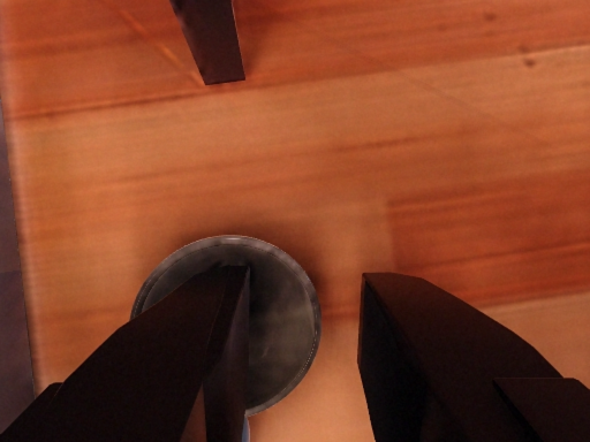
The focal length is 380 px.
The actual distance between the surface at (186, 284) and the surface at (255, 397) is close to 1.2 in.
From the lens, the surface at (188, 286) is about 2.6 in away.
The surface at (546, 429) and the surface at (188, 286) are 2.0 in apart.
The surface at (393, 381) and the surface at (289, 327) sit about 1.5 in from each other.
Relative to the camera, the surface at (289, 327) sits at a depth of 3.4 in.
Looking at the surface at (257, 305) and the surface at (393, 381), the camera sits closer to the surface at (393, 381).
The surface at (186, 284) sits 2.6 in from the camera.
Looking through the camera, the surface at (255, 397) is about 3.1 in away.
